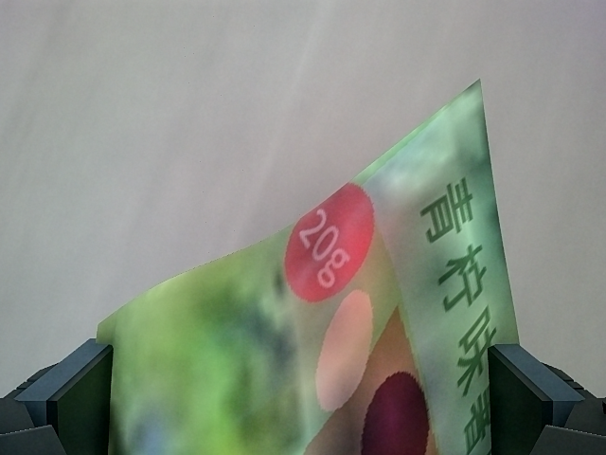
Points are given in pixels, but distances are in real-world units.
[request] Distance between the spot at [302, 426] and the spot at [589, 269] please
Tell me briefly.
[reply] About 16.6 centimetres.
[request] Distance between the spot at [495, 204] and the spot at [582, 358] please
Tell me briefly.
[reply] About 13.5 centimetres.
[request] Distance between the spot at [305, 329] and the spot at [64, 55] please
Tell me briefly.
[reply] About 18.6 centimetres.
[request] Check which of the spot at [302, 426] and the spot at [589, 269] is farther from the camera. Tell me briefly.
[reply] It's the spot at [589, 269].
[request] Give me the depth of the spot at [305, 329]. Tell me briefly.
[reply] Approximately 10.7 centimetres.
[request] Is the spot at [582, 358] in front of the spot at [511, 445], as seen from the camera? True or false?
[reply] False
[request] Compute the depth of the spot at [495, 204] in camera coordinates. Tell me briefly.
[reply] I'd say 12.2 centimetres.
[request] Range to the spot at [64, 55]? Tell me briefly.
[reply] Its depth is about 24.6 centimetres.
